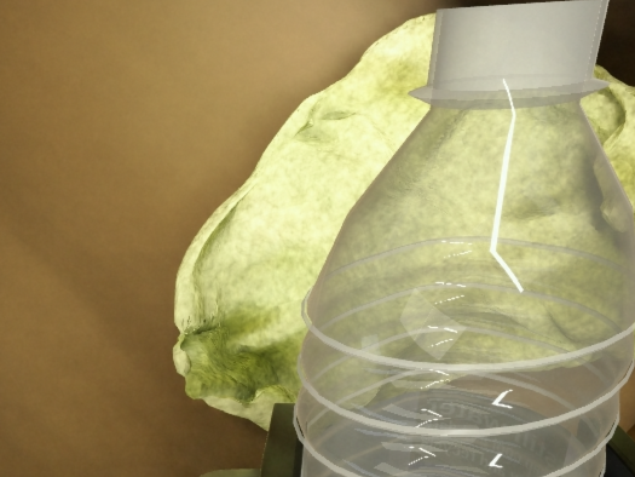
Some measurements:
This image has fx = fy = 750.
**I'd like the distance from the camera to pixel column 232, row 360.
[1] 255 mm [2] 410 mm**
1

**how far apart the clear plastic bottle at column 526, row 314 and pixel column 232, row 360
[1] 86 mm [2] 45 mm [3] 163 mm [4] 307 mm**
3

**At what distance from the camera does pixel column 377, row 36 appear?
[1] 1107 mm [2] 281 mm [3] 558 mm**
2

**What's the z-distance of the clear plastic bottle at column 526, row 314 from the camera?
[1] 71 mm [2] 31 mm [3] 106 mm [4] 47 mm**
3

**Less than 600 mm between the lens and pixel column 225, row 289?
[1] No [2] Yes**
2

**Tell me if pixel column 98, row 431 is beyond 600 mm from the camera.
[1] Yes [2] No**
2

